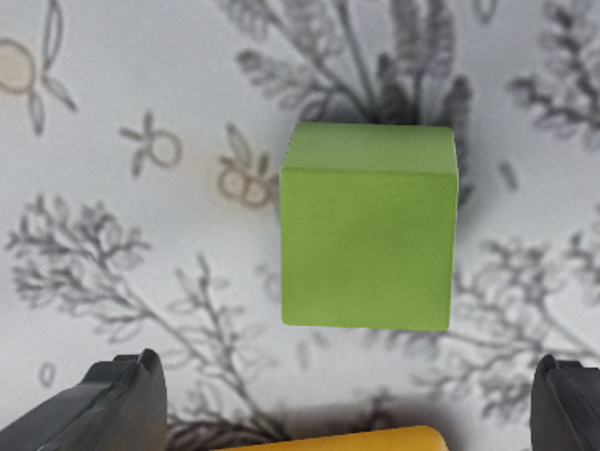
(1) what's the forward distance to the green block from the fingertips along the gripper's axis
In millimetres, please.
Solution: 25 mm or so.
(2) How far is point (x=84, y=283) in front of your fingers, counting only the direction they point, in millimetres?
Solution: Still 41 mm.
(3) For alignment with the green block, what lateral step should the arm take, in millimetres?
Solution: About 4 mm right, I think.
